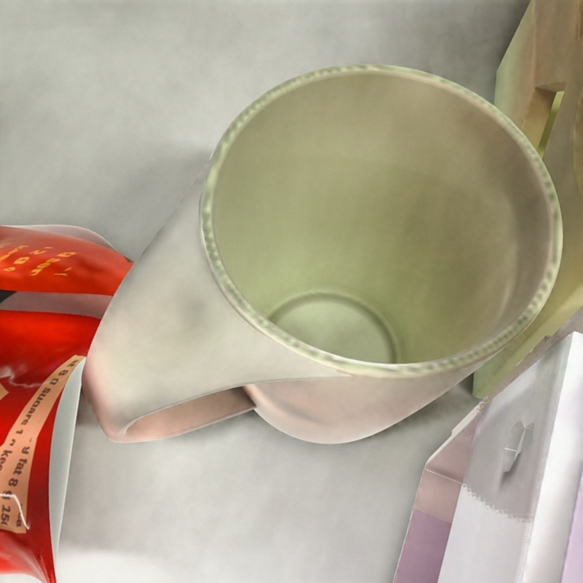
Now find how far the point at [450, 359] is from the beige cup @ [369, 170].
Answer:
around 8.1 cm
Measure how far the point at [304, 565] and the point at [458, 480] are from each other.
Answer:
around 5.6 cm
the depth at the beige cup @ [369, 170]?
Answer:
around 24.0 cm
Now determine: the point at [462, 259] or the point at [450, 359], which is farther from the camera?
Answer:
the point at [462, 259]
